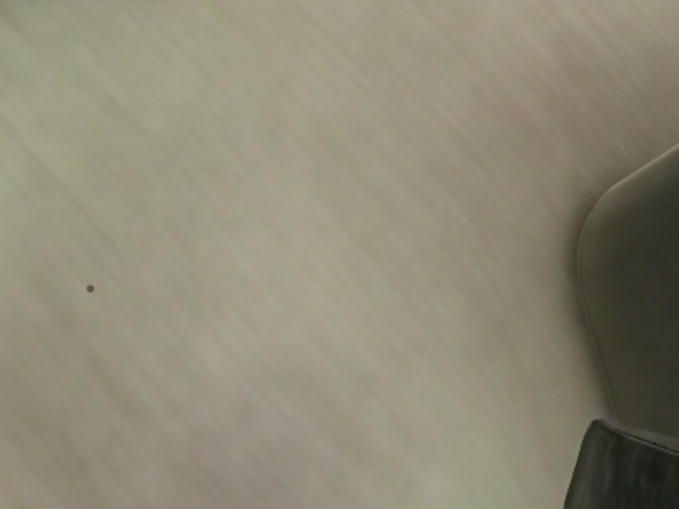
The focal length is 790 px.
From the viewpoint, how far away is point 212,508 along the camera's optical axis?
0.827ft

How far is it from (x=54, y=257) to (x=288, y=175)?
0.085 m

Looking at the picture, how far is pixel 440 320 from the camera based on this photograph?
0.279 metres

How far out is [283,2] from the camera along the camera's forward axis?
0.286m

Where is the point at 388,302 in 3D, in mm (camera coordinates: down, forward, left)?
(17, 276, -17)

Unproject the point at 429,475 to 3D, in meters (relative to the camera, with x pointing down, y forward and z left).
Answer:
(0.076, 0.270, -0.033)

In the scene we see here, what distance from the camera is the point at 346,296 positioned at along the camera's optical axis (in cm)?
27.3

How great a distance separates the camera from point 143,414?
0.828ft

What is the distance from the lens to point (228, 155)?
272mm

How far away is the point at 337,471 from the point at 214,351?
0.192 feet

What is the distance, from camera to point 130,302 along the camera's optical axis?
257 millimetres

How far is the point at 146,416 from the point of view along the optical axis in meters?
0.252

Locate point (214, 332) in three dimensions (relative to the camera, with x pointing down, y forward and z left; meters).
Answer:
(0.026, 0.262, 0.042)

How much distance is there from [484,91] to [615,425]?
0.234m

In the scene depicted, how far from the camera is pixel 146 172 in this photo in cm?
26.5
